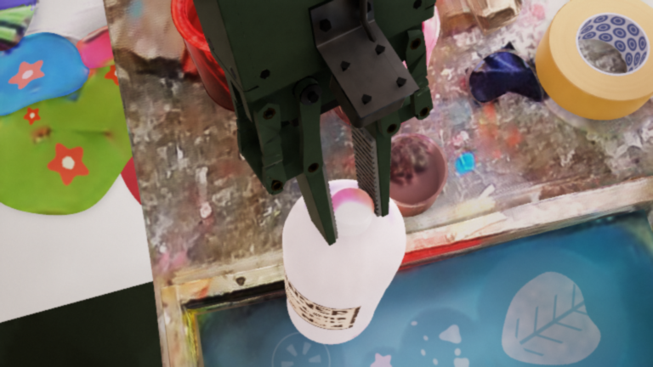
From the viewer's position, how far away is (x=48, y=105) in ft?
4.62

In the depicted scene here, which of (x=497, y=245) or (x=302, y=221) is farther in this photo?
(x=497, y=245)

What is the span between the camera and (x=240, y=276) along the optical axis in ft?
2.02

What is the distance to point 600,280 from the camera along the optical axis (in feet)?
2.08

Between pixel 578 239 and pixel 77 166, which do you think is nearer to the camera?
pixel 578 239

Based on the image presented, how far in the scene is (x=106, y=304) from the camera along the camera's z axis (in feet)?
3.10

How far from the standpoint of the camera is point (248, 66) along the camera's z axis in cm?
23.1

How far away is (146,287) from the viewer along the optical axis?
95.3cm

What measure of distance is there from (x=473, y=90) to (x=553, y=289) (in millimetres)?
240

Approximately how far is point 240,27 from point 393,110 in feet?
0.24

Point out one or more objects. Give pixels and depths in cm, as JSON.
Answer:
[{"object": "navy cloth rag", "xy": [491, 74], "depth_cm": 70.7}]

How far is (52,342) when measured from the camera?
0.93 metres

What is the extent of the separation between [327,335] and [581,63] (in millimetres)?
406

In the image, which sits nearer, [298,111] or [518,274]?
[298,111]

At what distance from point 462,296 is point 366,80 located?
44.5cm

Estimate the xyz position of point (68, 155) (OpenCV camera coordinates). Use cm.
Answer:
(-57.7, -6.4, 136.1)

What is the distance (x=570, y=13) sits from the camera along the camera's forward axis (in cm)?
68.5

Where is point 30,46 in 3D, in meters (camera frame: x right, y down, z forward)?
(-0.709, -0.328, 1.455)
